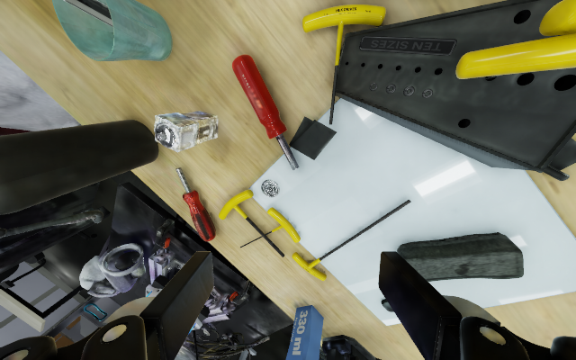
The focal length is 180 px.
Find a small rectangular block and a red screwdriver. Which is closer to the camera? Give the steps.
Small rectangular block: pixel (200, 122), depth ≈ 24.2 cm
Red screwdriver: pixel (255, 89), depth ≈ 21.6 cm
Depths: 21.6 < 24.2
Closer: red screwdriver
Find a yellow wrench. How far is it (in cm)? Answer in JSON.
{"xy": [556, 47], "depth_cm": 7.7}
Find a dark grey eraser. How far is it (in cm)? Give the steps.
Position in the image: (450, 252)
Opposite edges: (459, 236), (461, 278)
Apparent size = √((461 - 459)² + (278 - 236)²) = 42 px
Actual size ≈ 5.6 cm
Distance from the camera = focal length × actual size / apparent size = 180 × 5.6 / 42 = 24.0 cm
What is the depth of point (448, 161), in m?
0.21
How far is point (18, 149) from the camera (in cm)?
19.3
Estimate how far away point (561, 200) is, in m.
0.20
